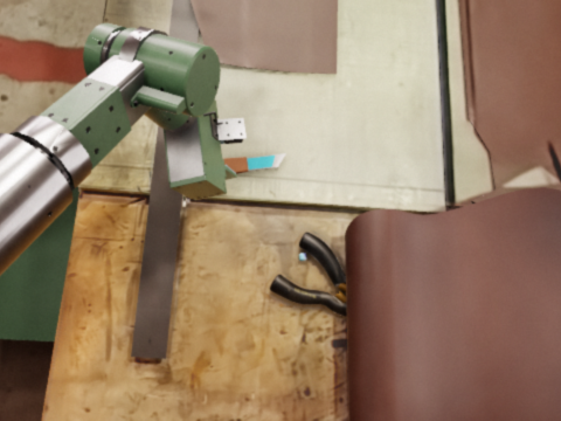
Q1. Is the gap between the camera and point (531, 276) smaller than 130cm?
Options: No | Yes
A1. Yes

Q2. Depth difference? the brown-handled knife located at (255, 163) vs. point (0, 241).
Options: 26.0cm | 45.2cm | 8.6cm | 14.9cm
A2. 45.2cm

Q3. Distance from camera: which is greater, point (210, 129) or point (514, 168)?
Options: point (210, 129) | point (514, 168)
A3. point (514, 168)

Q4. What's the distance to the long flat grey strip located at (161, 262) from the camera position?
Options: 64.0cm | 30.9cm
A4. 64.0cm

Q5. The black-handled pliers located at (314, 246) closer than point (70, 163)?
Options: No | Yes
A5. No

Q6. How far does point (181, 154) lie from the point of view of this shot?
Options: 30.3cm | 47.9cm
A6. 47.9cm

